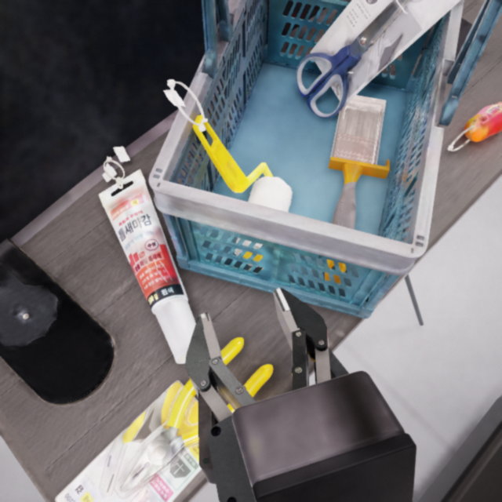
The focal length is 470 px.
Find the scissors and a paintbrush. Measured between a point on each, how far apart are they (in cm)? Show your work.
Scissors: pixel (391, 32), depth: about 44.6 cm
Paintbrush: pixel (352, 130), depth: about 51.7 cm
Gap in the image plane: about 7.8 cm
Depth gap = 51.7 - 44.6 = 7.1 cm
Straight-line distance = sqrt(gap in the image plane^2 + depth gap^2) = sqrt(7.8^2 + 7.1^2) = 10.5 cm
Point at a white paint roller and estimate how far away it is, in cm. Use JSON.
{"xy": [271, 191], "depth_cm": 45.8}
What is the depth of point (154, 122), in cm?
54.2
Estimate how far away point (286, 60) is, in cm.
56.4
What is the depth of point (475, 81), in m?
0.568
